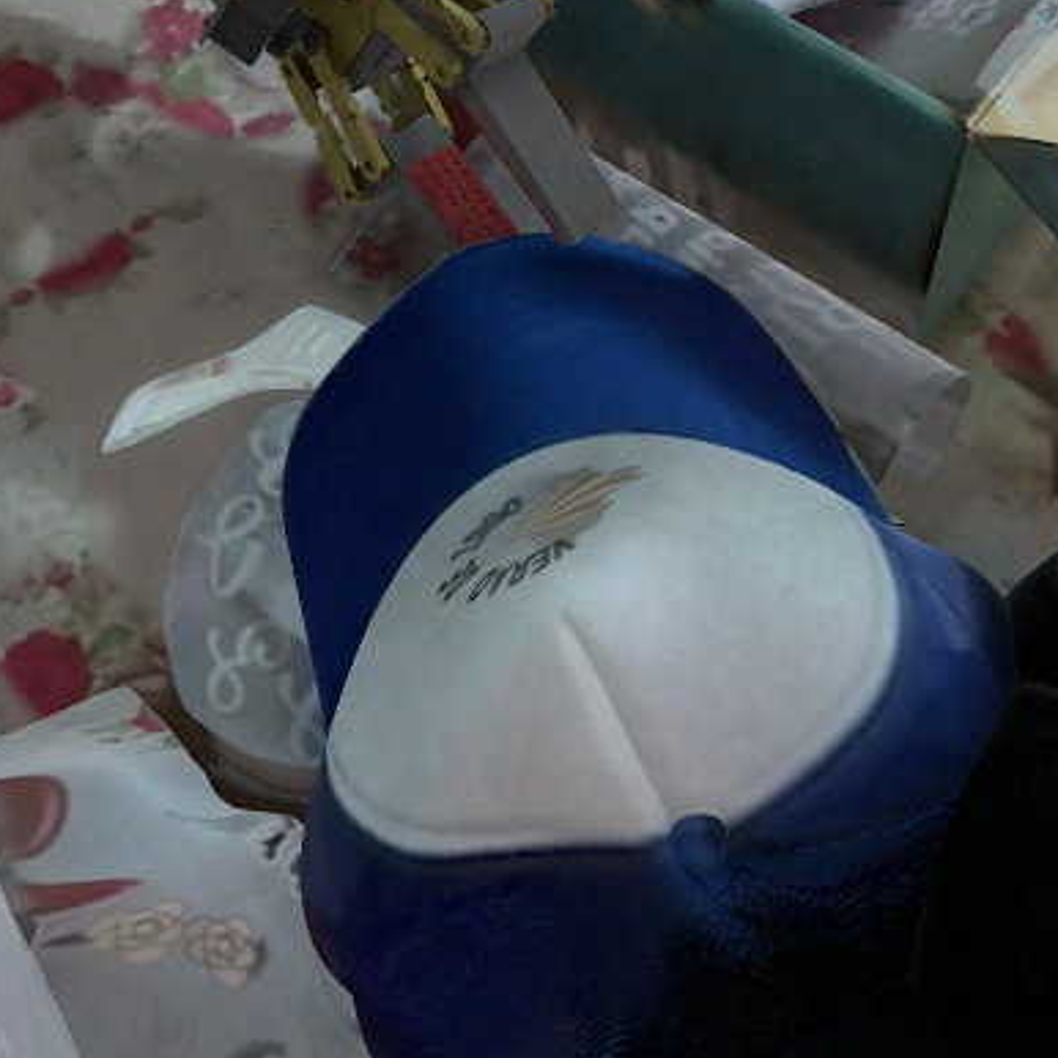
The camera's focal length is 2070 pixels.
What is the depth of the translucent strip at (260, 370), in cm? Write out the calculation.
Actual span: about 9.8 cm
Endpoints: (101, 450), (356, 323)
Span in the image = sqrt((356 - 101)^2 + (450 - 323)^2) = 285 px
Depth = focal length * actual span / span in the image = 2070 * 9.8 / 285 = 71.2 cm
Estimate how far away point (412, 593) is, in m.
0.596
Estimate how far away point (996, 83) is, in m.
0.651
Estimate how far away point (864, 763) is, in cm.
53.3
